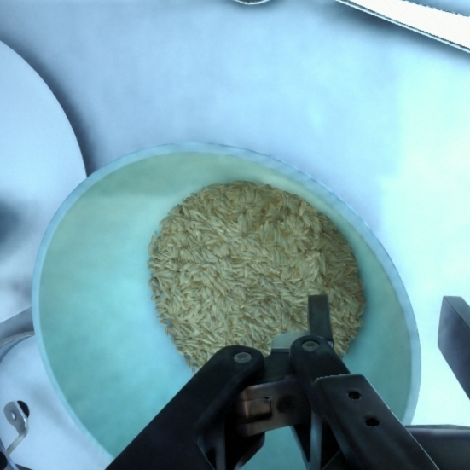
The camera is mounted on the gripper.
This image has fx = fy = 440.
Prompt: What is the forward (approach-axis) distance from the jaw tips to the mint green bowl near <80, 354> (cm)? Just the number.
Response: 1.6

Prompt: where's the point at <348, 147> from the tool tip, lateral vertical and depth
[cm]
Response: left 0.9; up 6.0; forward 5.2

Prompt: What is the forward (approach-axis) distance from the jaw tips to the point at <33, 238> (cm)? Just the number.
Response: 3.1

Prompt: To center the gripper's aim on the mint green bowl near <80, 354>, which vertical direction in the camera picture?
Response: down

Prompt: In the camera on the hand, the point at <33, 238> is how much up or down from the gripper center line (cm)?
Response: up 2.2

